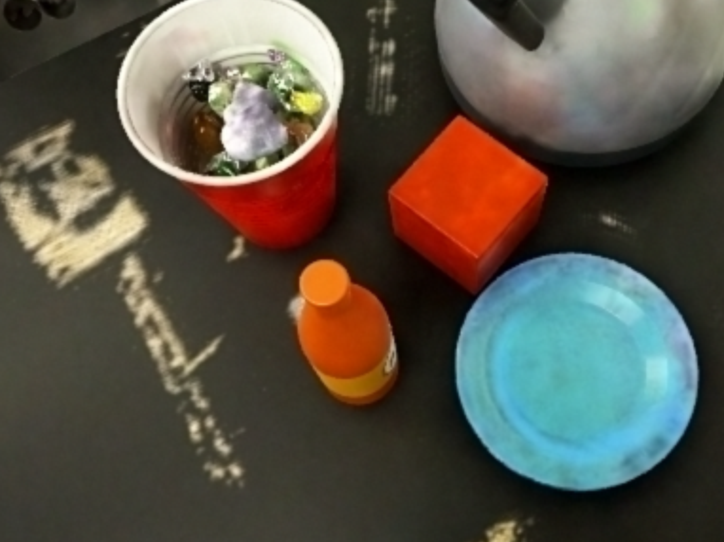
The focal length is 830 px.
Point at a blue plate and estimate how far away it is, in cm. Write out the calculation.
Location: (537, 395)
Opposite edges: (454, 371), (696, 371)
Size in pixels = 696 - 454 = 242 px
Physical size: about 9.8 cm
Distance from the camera = focal length * physical size / size in pixels = 830 * 9.8 / 242 = 33.6 cm
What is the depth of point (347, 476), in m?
0.337
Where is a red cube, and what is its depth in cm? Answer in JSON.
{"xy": [465, 228], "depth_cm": 32.4}
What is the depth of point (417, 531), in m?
0.330
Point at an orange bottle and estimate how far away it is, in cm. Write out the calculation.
Location: (361, 357)
Opposite edges: (301, 346), (388, 317)
Size in pixels = sqrt((388 - 301)^2 + (346 - 317)^2) = 92 px
Physical size: about 3.2 cm
Distance from the camera = focal length * physical size / size in pixels = 830 * 3.2 / 92 = 28.9 cm
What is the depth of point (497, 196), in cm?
32.9
